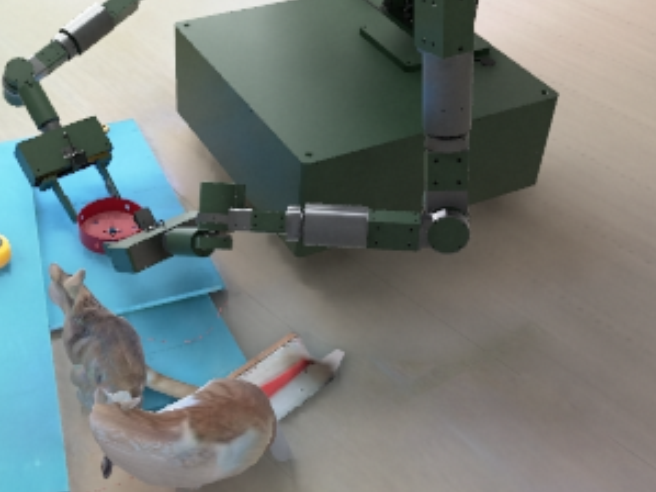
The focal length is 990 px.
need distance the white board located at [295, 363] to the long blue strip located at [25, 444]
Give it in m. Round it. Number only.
0.4
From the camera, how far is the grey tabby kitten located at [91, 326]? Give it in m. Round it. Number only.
1.4
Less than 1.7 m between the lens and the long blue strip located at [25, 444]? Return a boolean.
True
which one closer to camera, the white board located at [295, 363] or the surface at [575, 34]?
white board located at [295, 363]
